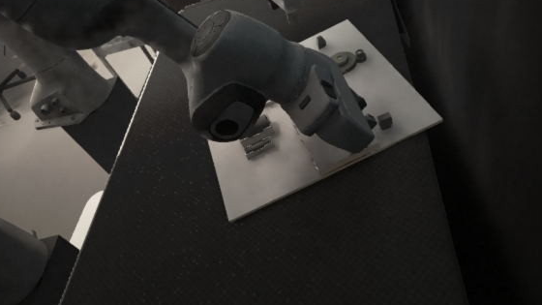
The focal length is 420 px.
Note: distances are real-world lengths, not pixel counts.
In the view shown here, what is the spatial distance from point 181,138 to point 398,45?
482 mm

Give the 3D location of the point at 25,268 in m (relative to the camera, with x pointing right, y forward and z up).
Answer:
(-0.423, 0.748, -0.200)

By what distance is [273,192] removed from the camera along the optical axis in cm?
69.7

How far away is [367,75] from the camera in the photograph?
803mm

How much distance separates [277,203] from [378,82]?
29.9cm

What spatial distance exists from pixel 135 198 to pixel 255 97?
1.263 feet

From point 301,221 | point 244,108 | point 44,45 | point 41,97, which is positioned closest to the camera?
point 244,108

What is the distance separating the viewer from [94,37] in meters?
0.465

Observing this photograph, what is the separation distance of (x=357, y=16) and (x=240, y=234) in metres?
0.573

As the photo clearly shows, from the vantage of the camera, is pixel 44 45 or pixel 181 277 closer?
pixel 181 277

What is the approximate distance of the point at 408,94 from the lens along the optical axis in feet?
2.406

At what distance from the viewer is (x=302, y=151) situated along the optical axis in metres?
0.734

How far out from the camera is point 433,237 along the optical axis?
559 mm

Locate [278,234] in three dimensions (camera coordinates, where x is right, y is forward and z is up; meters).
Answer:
(0.011, 0.650, -0.126)

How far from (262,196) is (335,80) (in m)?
0.221

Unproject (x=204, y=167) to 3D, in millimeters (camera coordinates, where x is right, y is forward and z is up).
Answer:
(-125, 804, -29)

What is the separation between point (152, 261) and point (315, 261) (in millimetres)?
277

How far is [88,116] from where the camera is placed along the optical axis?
3.564 feet

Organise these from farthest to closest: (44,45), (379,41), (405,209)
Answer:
1. (44,45)
2. (379,41)
3. (405,209)

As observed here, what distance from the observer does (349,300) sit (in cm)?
54.6

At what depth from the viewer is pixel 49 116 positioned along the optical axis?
1.103 metres

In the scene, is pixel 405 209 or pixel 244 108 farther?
pixel 405 209

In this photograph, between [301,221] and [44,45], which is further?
[44,45]
